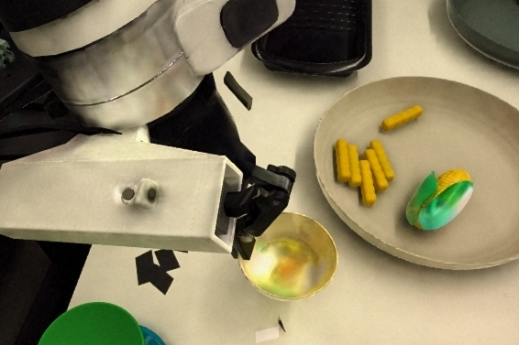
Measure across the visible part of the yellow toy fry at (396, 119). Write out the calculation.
Actual size ≈ 5.3 cm
Endpoints: (381, 127), (421, 108)
Size in the image = √((421 - 381)² + (127 - 108)²) = 44 px
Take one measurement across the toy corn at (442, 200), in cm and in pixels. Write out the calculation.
Actual size ≈ 4.5 cm
Endpoints: (419, 185), (459, 212)
Size in the image = √((459 - 419)² + (212 - 185)²) = 48 px
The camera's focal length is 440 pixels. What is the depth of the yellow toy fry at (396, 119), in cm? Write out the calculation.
Depth = focal length · actual size / size in the image = 440 · 5.3 / 44 = 53.0 cm
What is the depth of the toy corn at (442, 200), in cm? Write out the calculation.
Depth = focal length · actual size / size in the image = 440 · 4.5 / 48 = 41.2 cm
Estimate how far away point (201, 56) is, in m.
0.21
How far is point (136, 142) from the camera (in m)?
0.20
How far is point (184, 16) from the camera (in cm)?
19.5
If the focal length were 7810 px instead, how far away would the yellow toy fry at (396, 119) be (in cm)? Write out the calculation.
Depth = focal length · actual size / size in the image = 7810 · 5.3 / 44 = 940.8 cm
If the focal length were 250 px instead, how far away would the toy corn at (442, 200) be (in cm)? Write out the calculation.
Depth = focal length · actual size / size in the image = 250 · 4.5 / 48 = 23.4 cm
